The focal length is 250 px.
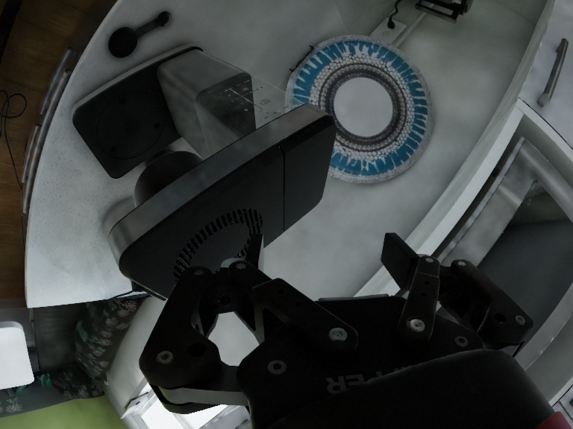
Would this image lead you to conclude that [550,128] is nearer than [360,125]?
Yes

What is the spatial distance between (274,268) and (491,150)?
0.691 metres

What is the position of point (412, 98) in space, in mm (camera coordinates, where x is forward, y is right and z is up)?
(601, 357, 330)

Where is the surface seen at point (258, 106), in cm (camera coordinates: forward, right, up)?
(24.9, -3.0, 11.4)

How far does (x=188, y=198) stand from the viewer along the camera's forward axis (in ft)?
0.611

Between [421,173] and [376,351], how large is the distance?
695 millimetres

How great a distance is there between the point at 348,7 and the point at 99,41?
0.642 m

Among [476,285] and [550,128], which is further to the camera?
[550,128]

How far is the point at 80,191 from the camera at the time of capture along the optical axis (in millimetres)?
394

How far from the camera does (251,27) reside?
427 mm

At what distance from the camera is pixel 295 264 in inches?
30.75

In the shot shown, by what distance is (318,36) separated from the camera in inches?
22.24

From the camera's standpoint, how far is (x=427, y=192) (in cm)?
63.0

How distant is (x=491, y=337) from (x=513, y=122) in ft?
1.185

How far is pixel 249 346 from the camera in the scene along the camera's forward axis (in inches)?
32.72

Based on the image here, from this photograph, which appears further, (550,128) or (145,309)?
(145,309)

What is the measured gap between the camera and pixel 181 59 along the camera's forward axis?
326 mm
